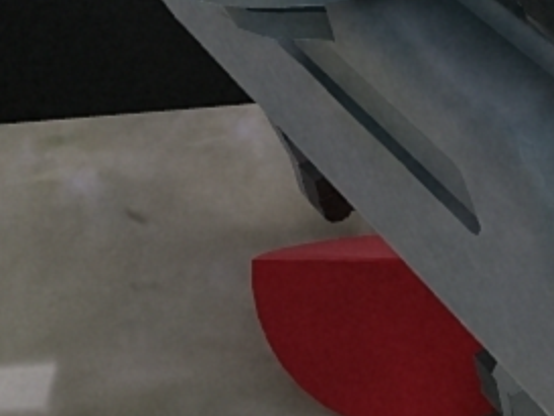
Q: Figure out the depth difference between point (x=384, y=366) and the closer point (x=390, y=149)
A: 7.3 centimetres
Q: depth of point (x=481, y=396)
A: 33.8 centimetres
Q: Please report how much more distance separates the camera from point (x=21, y=94) than from point (x=248, y=291).
A: 37.9 centimetres
Q: please estimate depth for point (x=39, y=104)
A: 77.1 centimetres
Q: What is the Euclidean distance between point (x=39, y=104) and point (x=390, y=149)?
A: 52.2 centimetres
